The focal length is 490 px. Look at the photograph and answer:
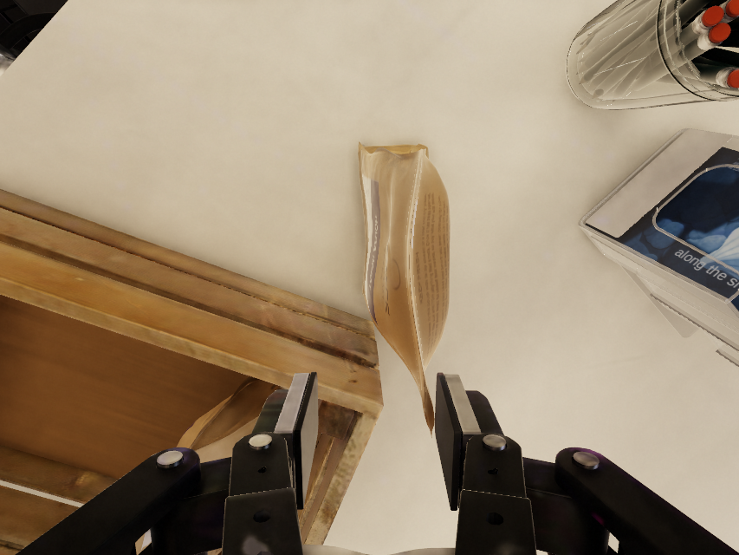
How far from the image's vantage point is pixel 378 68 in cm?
35.9

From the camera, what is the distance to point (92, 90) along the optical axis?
0.36 m

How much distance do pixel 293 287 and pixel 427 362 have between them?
16.9cm

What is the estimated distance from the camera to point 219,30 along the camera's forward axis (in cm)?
35.0

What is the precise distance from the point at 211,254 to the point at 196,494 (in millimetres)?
306

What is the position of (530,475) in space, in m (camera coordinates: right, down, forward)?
(0.035, 0.043, 0.106)

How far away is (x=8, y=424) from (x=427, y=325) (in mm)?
382

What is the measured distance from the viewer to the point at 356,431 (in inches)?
10.80

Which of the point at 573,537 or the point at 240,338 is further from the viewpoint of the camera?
the point at 240,338

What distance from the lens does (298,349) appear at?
11.78 inches

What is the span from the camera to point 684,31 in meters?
0.22

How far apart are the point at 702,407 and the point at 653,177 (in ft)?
0.73

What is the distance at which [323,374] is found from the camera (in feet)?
0.92

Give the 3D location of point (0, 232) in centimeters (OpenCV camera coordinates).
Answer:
(-22.2, -2.7, 29.4)

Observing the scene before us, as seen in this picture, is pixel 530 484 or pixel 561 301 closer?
pixel 530 484

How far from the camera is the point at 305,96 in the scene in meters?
0.36

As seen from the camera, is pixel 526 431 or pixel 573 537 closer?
pixel 573 537
